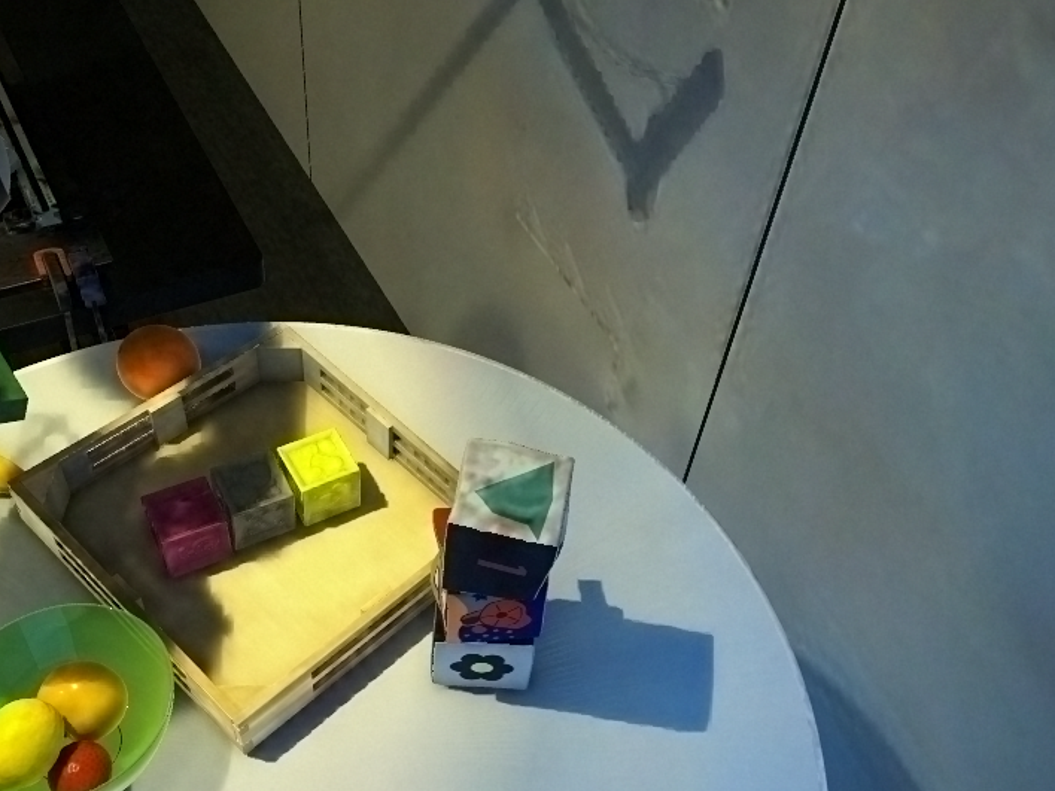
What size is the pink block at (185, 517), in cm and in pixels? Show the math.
Physical span ≈ 7.4 cm
Opposite edges: (173, 485), (203, 567)
Apparent span = √((203 - 173)² + (567 - 485)²) = 87 px
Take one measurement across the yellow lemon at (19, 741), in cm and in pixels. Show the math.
Physical span ≈ 5.6 cm
Opposite edges: (2, 707), (39, 780)
Apparent span = √((39 - 2)² + (780 - 707)²) = 82 px
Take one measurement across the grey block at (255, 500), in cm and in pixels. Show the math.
Physical span ≈ 7.4 cm
Opposite edges: (240, 457), (269, 537)
Apparent span = √((269 - 240)² + (537 - 457)²) = 85 px
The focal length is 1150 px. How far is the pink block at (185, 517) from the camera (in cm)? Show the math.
Depth = focal length · physical span / apparent span = 1150 · 7.4 / 87 = 97.8 cm
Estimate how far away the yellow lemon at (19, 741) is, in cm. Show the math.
Depth = focal length · physical span / apparent span = 1150 · 5.6 / 82 = 78.5 cm
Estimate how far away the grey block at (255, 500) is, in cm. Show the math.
Depth = focal length · physical span / apparent span = 1150 · 7.4 / 85 = 100.1 cm
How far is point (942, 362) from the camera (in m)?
1.173
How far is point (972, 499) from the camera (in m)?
1.202
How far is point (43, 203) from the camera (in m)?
1.224
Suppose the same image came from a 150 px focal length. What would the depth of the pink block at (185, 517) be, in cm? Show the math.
Depth = focal length · physical span / apparent span = 150 · 7.4 / 87 = 12.8 cm
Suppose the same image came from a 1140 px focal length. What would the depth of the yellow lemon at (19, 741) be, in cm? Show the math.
Depth = focal length · physical span / apparent span = 1140 · 5.6 / 82 = 77.9 cm
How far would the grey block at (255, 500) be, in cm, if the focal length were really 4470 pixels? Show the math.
Depth = focal length · physical span / apparent span = 4470 · 7.4 / 85 = 389.2 cm
